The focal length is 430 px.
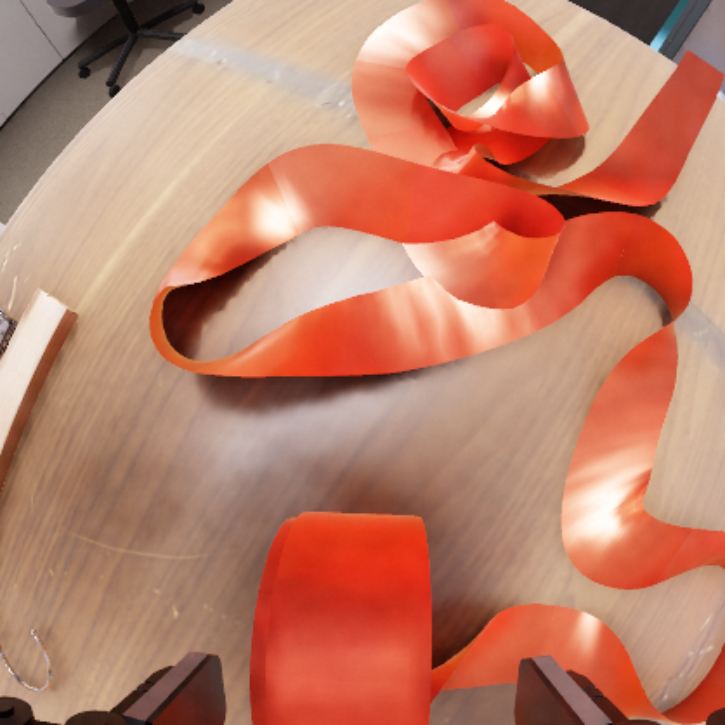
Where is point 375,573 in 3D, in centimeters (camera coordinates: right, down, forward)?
(0.3, 4.7, 8.9)

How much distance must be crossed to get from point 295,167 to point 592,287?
140 millimetres

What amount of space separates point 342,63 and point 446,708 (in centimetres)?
33.1

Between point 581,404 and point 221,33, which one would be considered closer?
point 581,404

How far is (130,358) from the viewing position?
7.02 inches

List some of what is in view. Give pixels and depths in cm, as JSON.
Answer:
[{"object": "red orange ribbon", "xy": [311, 689], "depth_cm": 7.1}]

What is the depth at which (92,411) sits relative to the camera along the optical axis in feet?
0.57

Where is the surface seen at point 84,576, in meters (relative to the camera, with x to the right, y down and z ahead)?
(-0.132, 0.096, 0.156)

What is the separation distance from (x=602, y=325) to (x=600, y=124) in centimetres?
12.9

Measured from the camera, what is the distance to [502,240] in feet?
0.51

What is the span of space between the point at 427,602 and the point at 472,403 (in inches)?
3.77

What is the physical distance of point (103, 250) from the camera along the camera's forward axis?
193mm

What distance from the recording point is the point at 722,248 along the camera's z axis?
179 millimetres

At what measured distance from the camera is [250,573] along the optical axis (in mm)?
155

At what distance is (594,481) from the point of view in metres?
0.15

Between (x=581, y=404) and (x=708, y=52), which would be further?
(x=708, y=52)

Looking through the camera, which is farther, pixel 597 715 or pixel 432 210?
pixel 432 210

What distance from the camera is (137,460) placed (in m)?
0.17
